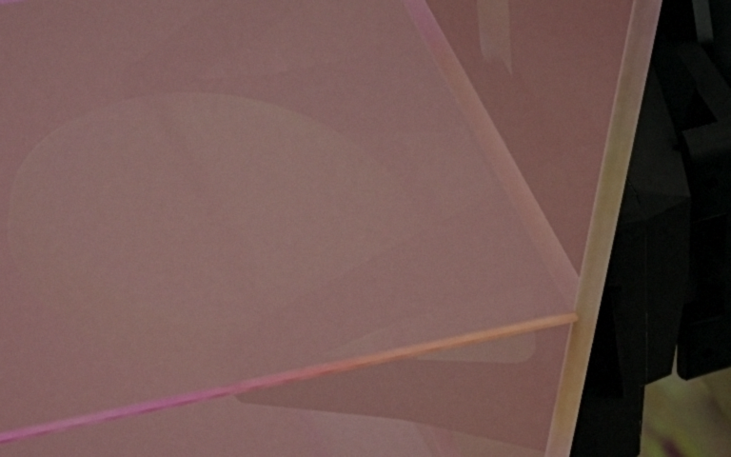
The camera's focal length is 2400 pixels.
In camera coordinates, pixel 713,289 has a depth of 18.4in.
A straight line from pixel 713,289 to pixel 602,394 would be 1.3in long.
Looking through the camera, pixel 713,317 is about 18.3in away.
Relative to the camera, pixel 687,125 sits at a depth of 17.9in.
Pixel 640,327 appears at a camera distance of 17.3in.
Along the camera's viewing axis, pixel 602,394 is 17.8in out.
Pixel 605,333 has a depth from the camera of 17.7in.
